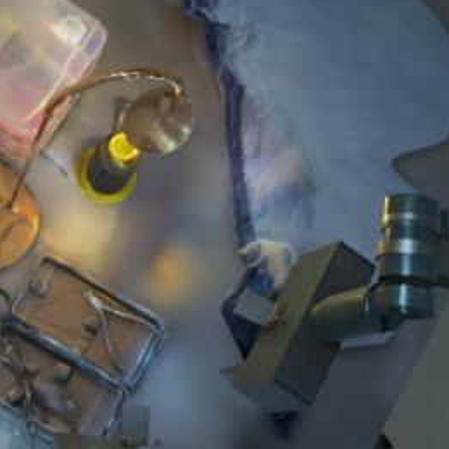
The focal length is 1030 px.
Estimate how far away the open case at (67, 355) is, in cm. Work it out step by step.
True size ≈ 15.2 cm
Edges: (3, 324), (128, 386)
Size in pixels = √((128 - 3)² + (386 - 324)²) = 140 px
Depth = focal length · true size / size in pixels = 1030 · 15.2 / 140 = 111.8 cm
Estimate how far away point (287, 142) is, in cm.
128.5
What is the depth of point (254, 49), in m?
1.322
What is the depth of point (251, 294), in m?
1.000
